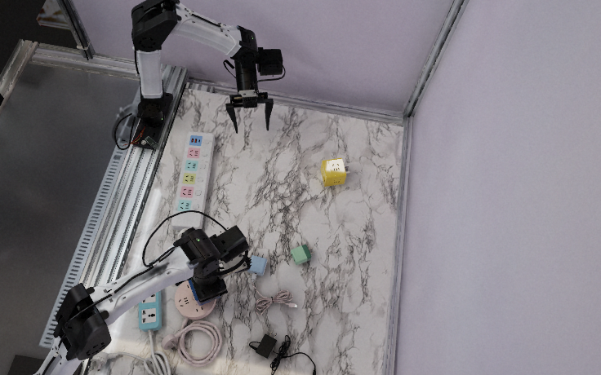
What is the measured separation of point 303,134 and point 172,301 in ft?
2.028

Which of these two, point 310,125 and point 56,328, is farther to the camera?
point 310,125

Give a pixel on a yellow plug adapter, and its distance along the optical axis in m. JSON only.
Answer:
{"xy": [336, 169], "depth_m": 1.389}

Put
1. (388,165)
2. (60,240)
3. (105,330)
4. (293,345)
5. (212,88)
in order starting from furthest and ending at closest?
(212,88), (388,165), (60,240), (293,345), (105,330)

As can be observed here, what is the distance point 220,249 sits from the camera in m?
1.015

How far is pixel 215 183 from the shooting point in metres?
1.413

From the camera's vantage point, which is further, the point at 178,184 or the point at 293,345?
the point at 178,184

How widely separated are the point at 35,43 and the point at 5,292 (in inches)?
32.25

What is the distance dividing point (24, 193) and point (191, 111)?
521 millimetres

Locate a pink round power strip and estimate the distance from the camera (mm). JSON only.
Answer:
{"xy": [194, 310], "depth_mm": 1222}

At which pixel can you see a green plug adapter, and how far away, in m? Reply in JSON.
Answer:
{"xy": [300, 251], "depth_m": 1.309}

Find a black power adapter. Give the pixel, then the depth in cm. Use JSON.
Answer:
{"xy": [269, 346], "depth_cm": 119.5}

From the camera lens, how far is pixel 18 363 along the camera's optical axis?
45.75 inches

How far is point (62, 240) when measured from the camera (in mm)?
1314

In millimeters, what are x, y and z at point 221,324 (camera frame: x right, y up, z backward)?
(-199, -347, -1239)

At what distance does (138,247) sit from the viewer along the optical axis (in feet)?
4.315

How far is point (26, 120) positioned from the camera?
4.826ft

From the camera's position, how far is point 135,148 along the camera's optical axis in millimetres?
1449

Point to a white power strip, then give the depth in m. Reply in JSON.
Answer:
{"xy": [192, 191], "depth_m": 1.363}

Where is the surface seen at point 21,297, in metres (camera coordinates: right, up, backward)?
(-0.703, -0.279, -1.242)

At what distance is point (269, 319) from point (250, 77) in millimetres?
642

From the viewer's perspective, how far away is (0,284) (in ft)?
4.110
